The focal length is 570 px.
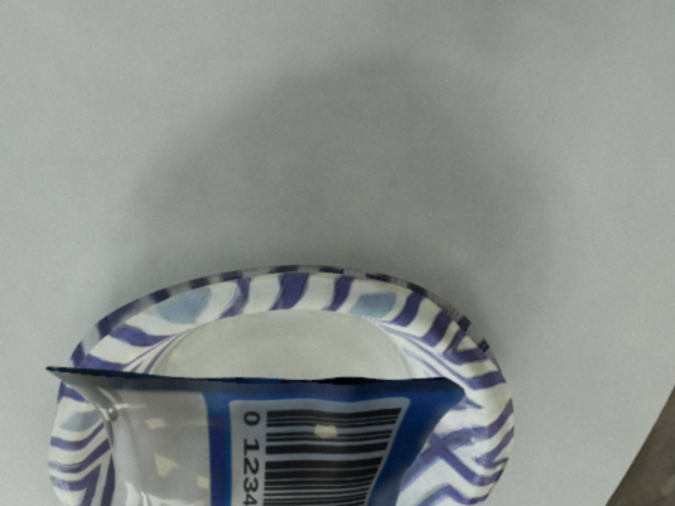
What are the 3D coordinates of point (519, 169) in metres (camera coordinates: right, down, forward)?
(0.062, -0.027, 0.186)

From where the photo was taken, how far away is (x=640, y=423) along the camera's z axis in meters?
0.257

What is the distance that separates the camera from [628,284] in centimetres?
21.6

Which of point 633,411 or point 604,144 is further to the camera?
point 633,411

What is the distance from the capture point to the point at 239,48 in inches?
6.05

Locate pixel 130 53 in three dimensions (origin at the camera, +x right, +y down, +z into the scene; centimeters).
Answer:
(-5.9, -5.7, 14.8)

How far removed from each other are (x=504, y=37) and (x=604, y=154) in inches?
2.35

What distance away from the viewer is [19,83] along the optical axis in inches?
5.71

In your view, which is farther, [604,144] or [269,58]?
[604,144]

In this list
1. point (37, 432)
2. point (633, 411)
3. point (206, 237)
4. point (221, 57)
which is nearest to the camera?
point (221, 57)

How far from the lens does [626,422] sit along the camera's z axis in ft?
0.833

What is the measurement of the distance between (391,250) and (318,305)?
0.052 m

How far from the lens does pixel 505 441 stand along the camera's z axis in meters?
0.177

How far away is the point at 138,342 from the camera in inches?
5.51

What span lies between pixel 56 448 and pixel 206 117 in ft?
0.367

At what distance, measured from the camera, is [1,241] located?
0.540 feet
